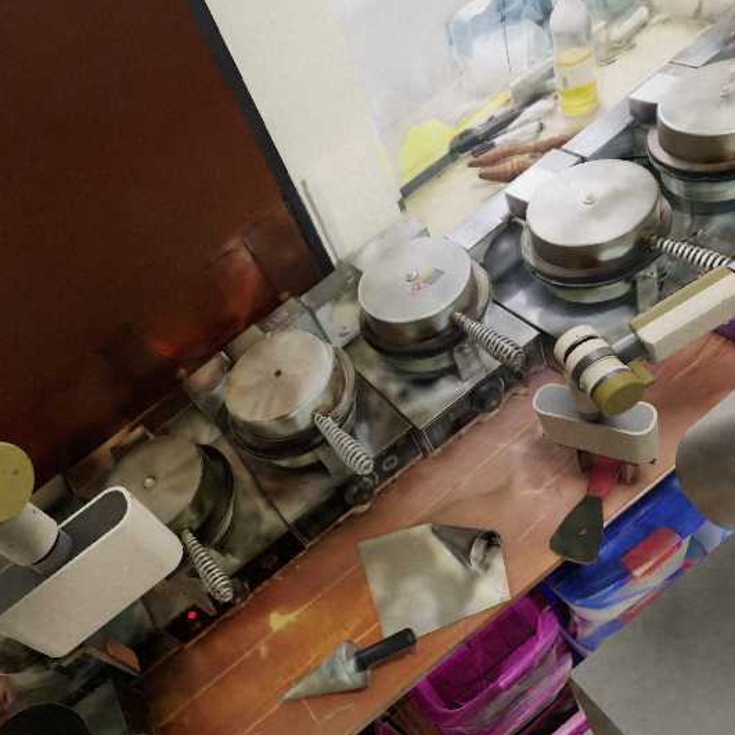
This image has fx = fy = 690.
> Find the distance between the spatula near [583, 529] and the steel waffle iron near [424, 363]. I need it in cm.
34
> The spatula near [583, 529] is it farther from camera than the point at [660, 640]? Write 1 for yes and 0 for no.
1
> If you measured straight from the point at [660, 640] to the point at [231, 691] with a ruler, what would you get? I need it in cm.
85
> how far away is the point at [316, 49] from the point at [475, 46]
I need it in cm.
56
